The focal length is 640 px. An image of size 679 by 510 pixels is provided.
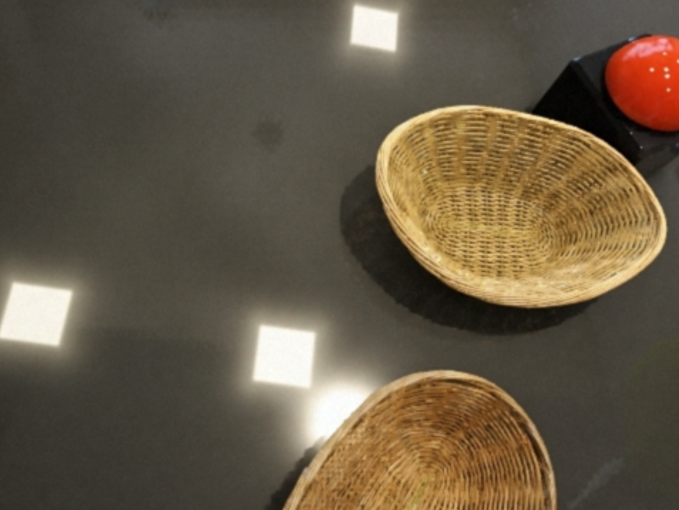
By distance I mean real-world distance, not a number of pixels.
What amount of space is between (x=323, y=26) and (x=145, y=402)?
387 millimetres

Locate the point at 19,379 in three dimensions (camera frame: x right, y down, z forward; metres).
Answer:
(-0.227, 0.088, 0.439)

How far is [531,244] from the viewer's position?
0.564 m

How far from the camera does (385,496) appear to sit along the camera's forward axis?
0.452 m

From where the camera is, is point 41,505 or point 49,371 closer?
point 41,505

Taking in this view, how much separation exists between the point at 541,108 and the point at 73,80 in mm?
422

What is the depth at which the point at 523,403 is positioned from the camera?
0.509 metres

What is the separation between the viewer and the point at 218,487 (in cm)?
43.8

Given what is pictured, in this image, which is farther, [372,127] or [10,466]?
[372,127]

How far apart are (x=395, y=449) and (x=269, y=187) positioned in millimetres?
235

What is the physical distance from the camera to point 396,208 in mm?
477

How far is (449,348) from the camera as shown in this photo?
20.28 inches

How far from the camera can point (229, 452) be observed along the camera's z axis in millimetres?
449

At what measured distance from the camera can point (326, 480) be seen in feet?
1.390

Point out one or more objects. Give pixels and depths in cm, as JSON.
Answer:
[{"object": "red domed black box", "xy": [642, 101], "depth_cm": 52.8}]

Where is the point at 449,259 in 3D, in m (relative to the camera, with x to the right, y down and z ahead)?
(0.091, 0.005, 0.537)

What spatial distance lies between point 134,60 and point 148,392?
29.5cm

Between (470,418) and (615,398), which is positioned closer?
(470,418)
